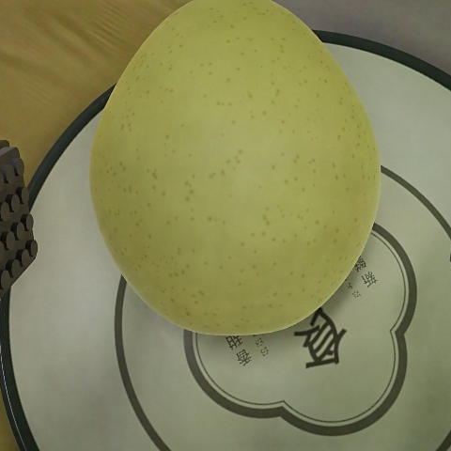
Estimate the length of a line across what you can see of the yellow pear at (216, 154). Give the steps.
Actual size: about 6.9 cm
Edge pixels: (127, 65), (343, 281)
Apparent size = sqrt((343 - 127)^2 + (281 - 65)^2) = 305 px
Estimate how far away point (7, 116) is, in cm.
18.3
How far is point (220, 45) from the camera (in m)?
0.11
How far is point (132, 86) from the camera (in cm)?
11.1
